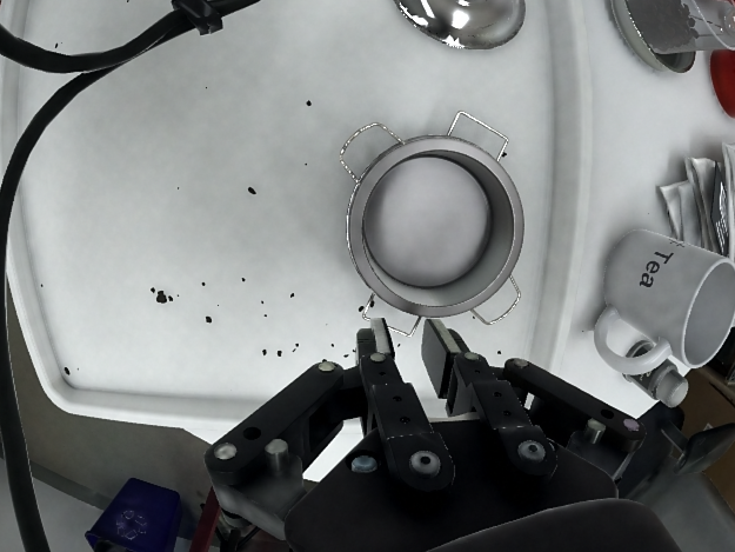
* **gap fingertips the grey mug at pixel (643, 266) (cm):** 19.4
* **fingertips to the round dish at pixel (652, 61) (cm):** 30.6
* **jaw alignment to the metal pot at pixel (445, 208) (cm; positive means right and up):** [+3.3, +5.7]
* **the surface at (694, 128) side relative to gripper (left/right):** right
